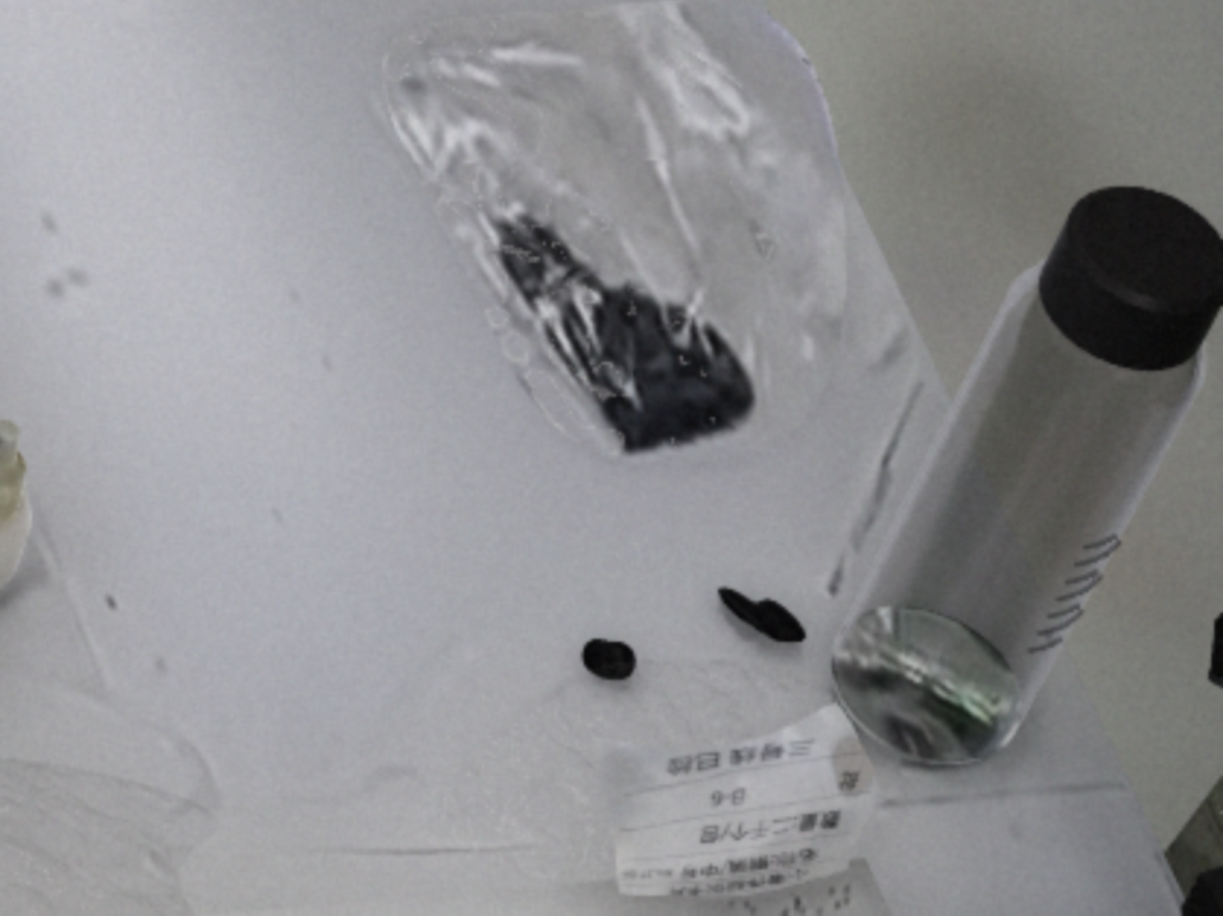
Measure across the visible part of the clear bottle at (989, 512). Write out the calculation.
True size ≈ 7.1 cm
Edges: (916, 475), (1102, 571)
Apparent size = √((1102 - 916)² + (571 - 475)²) = 209 px
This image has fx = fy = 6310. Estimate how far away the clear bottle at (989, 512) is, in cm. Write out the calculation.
Depth = focal length · true size / apparent size = 6310 · 7.1 / 209 = 214.4 cm
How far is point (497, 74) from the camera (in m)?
2.37
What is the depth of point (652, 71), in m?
2.40
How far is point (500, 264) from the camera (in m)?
2.31
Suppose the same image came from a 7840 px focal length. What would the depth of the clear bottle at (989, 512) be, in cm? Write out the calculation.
Depth = focal length · true size / apparent size = 7840 · 7.1 / 209 = 266.3 cm
